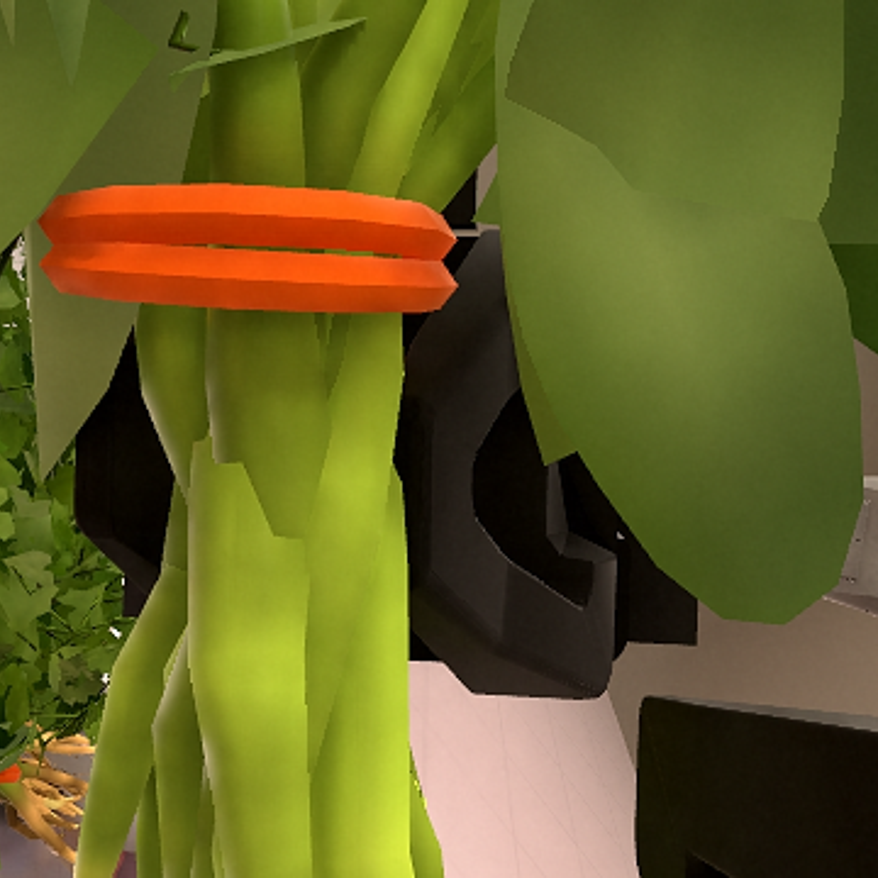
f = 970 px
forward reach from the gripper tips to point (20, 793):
0.245 metres
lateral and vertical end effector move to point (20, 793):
0.132 metres to the left, then 0.135 metres down
